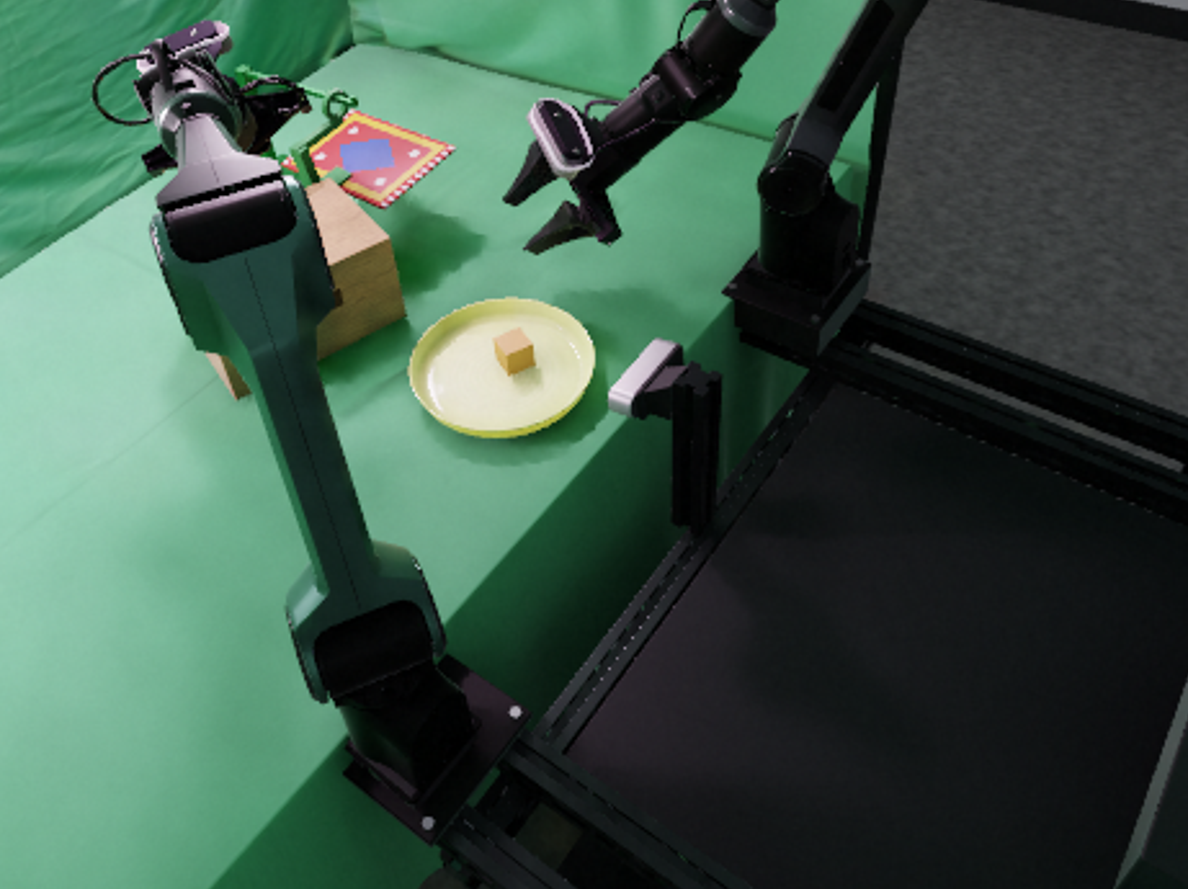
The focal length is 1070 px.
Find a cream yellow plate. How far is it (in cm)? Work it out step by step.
Pixel: (565, 359)
Opposite edges: (410, 368), (592, 368)
Size in the image = 592 - 410 = 182 px
Actual size ≈ 18.1 cm
Distance = focal length * actual size / size in the image = 1070 * 18.1 / 182 = 106.4 cm
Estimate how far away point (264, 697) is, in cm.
83.6
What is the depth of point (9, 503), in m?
1.012
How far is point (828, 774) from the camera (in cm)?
81.0
